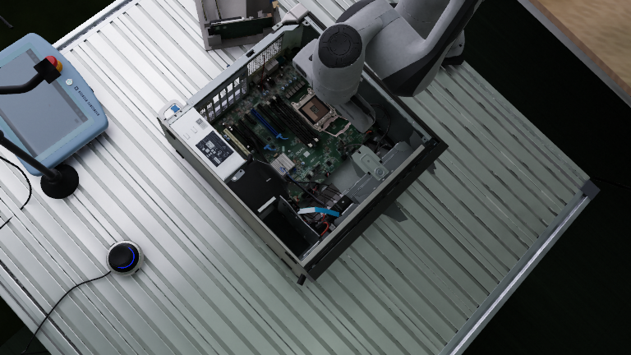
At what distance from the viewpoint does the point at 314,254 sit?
3.276ft

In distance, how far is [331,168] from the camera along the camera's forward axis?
1.20 meters

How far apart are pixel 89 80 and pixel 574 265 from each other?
1890mm

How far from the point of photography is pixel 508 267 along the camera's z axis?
1217 mm

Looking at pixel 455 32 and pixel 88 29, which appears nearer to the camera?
pixel 455 32

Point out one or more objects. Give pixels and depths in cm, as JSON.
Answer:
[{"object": "control knob", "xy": [125, 255], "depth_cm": 106.7}]

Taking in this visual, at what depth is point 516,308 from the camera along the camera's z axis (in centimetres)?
195.9

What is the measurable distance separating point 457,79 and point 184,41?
2.351ft

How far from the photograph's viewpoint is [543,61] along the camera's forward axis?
7.441ft

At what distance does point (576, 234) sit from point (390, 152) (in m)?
1.33

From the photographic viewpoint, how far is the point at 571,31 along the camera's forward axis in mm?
1467

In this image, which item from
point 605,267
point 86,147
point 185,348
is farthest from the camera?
point 605,267

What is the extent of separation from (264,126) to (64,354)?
663 millimetres

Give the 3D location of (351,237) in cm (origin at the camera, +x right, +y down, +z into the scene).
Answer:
(7.2, 12.2, 101.4)

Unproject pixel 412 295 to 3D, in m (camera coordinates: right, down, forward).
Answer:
(0.226, 0.275, 1.171)

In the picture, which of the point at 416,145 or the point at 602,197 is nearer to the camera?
the point at 416,145

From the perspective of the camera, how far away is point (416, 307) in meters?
1.17

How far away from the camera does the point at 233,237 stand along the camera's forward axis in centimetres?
115.7
